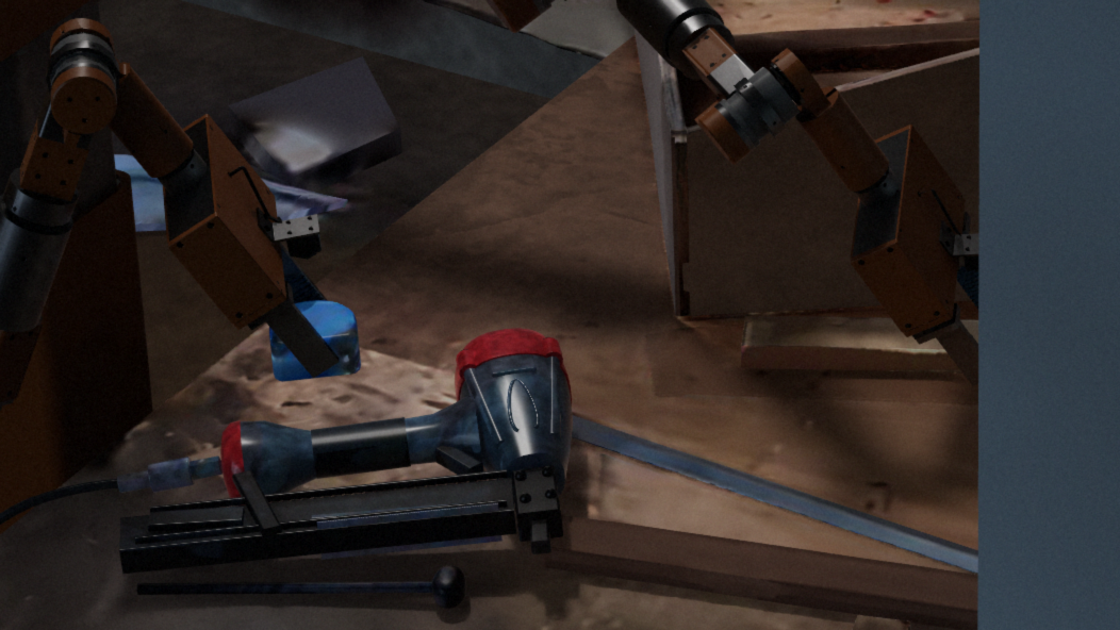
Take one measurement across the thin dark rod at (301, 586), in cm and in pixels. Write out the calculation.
Actual size ≈ 25.7 cm
Endpoints: (137, 586), (466, 586)
Size in pixels = 466 - 137 = 329 px
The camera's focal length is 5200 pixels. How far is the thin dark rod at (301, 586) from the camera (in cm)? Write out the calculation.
Depth = focal length · actual size / size in pixels = 5200 · 25.7 / 329 = 406.2 cm
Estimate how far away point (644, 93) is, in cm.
468.8
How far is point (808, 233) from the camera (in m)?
4.318
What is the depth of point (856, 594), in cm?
395.6
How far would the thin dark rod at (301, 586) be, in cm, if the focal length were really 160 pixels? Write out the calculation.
Depth = focal length · actual size / size in pixels = 160 · 25.7 / 329 = 12.5 cm
